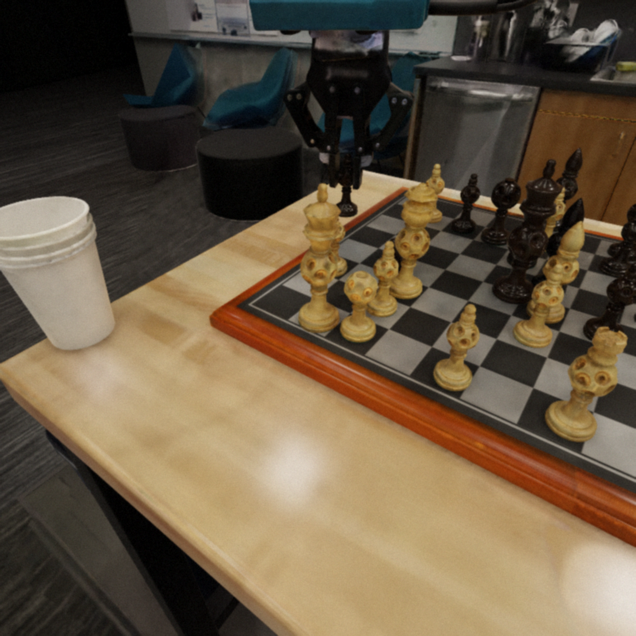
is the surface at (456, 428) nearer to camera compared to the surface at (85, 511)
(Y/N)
Y
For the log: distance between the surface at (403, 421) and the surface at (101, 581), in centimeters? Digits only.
122.1
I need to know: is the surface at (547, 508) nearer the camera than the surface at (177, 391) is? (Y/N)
Y
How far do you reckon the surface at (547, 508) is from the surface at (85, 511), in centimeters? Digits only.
141.2
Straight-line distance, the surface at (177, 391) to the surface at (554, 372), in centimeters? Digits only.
29.3
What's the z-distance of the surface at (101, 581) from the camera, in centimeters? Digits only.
115.1
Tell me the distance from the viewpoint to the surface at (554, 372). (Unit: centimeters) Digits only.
33.0
